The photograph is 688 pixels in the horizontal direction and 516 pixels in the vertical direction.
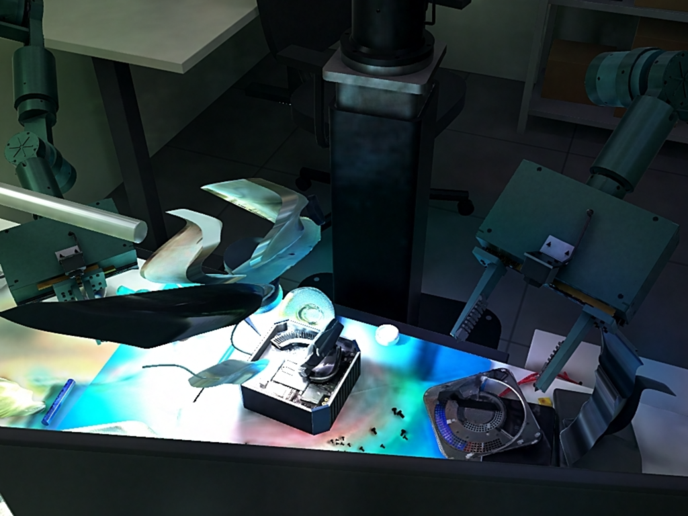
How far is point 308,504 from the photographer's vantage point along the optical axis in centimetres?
40.2

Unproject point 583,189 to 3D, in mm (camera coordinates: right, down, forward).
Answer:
(214, -62, 623)

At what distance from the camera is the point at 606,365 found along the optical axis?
719mm

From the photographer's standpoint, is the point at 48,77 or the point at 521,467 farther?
the point at 48,77

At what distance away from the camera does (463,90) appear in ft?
6.930

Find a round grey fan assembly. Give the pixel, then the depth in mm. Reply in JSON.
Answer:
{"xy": [478, 409], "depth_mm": 831}

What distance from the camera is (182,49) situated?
5.549ft

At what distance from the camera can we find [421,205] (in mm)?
1146

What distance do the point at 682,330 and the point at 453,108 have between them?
3.018 feet

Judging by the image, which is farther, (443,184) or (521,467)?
(443,184)

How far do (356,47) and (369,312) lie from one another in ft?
1.592

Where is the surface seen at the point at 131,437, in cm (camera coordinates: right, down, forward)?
(-11.9, 10.0, 39.0)

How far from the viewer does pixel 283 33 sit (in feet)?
6.426

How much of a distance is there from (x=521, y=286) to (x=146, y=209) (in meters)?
1.175

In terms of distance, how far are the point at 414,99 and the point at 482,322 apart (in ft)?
2.228

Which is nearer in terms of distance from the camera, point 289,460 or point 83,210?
point 289,460

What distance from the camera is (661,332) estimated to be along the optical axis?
2006 mm

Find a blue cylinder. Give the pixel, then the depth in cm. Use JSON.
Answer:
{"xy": [66, 388], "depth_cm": 87.2}

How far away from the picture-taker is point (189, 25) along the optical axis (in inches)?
70.94
